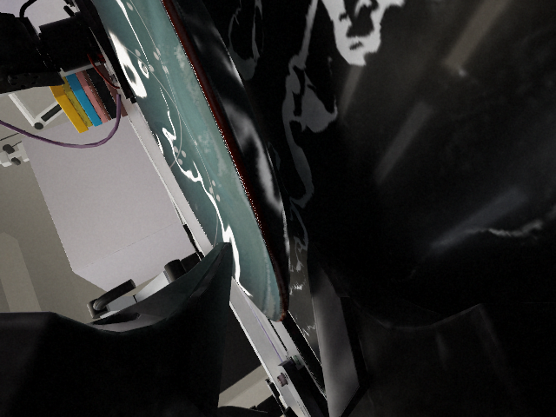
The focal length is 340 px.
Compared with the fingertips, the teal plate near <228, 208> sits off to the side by 3 cm to the left.
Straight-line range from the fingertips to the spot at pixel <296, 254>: 4 cm.
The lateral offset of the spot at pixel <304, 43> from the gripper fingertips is 1 cm to the right.
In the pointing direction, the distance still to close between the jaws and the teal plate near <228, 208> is 6 cm.
